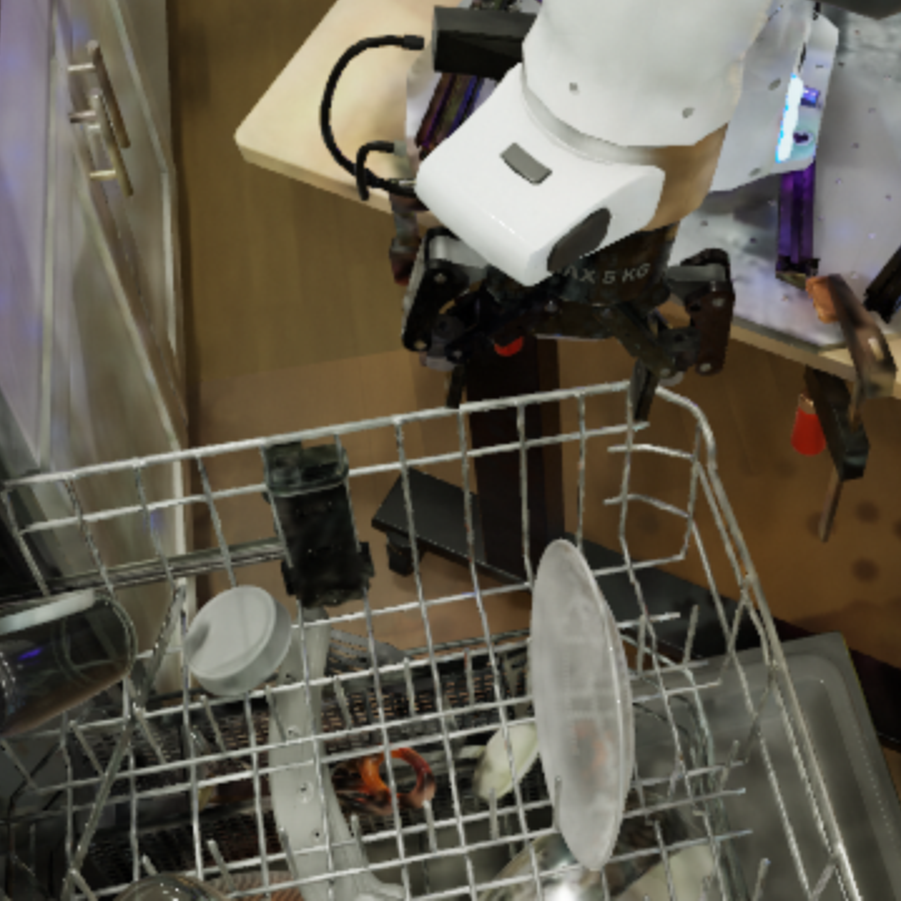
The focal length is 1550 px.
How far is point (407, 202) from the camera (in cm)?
114.7
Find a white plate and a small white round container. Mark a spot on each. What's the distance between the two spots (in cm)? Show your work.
White plate: pixel (596, 794), depth ≈ 97.1 cm
Small white round container: pixel (249, 628), depth ≈ 106.0 cm
Difference in the image plane ≈ 24.9 cm
Depth difference = 106.0 - 97.1 = 8.9 cm
Total distance = sqrt(difference in the image plane^2 + depth difference^2) = sqrt(24.9^2 + 8.9^2) = 26.4 cm
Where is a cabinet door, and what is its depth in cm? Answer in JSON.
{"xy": [104, 330], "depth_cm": 139.3}
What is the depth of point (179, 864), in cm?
130.9
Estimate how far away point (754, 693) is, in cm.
145.5
